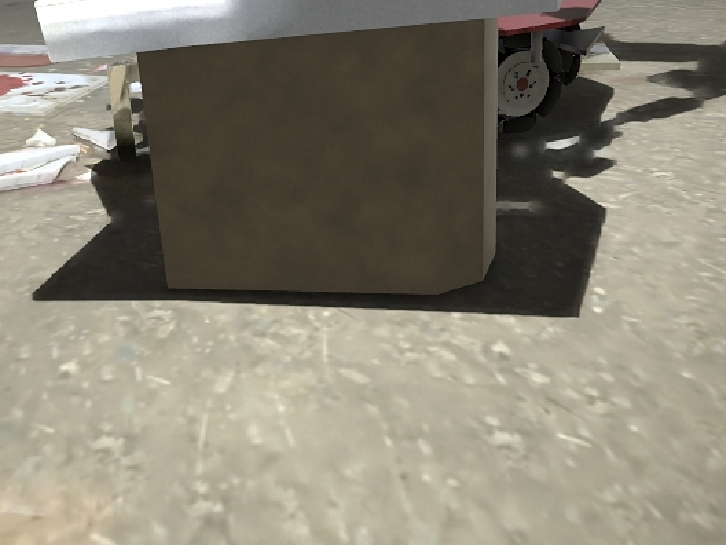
For the surface at 545,51 versus the surface at 219,209, the deeper object is the surface at 545,51.
From where the picture was taken, the surface at 213,76 is about 1.44 m away.
Of the surface at 492,205 and the surface at 316,7, the lower depth value goes to the surface at 316,7.
